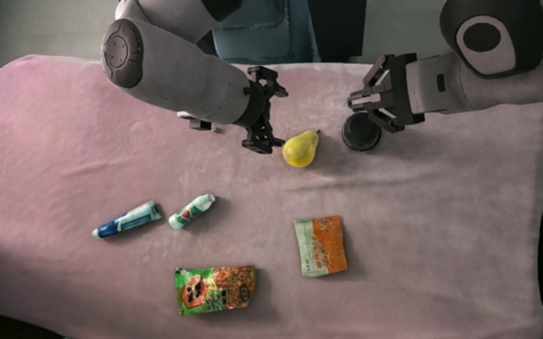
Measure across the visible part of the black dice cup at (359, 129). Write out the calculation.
Physical size ≈ 7.4 cm
Opposite edges: (347, 118), (373, 143)
Apparent size = √((373 − 347)² + (143 − 118)²) = 36 px
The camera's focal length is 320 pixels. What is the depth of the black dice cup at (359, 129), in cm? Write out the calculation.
Depth = focal length × physical size ÷ apparent size = 320 × 7.4 ÷ 36 = 65.8 cm
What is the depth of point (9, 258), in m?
0.901
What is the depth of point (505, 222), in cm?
62.9
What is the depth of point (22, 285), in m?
0.882
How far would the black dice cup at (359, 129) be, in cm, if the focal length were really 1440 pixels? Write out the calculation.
Depth = focal length × physical size ÷ apparent size = 1440 × 7.4 ÷ 36 = 296.0 cm
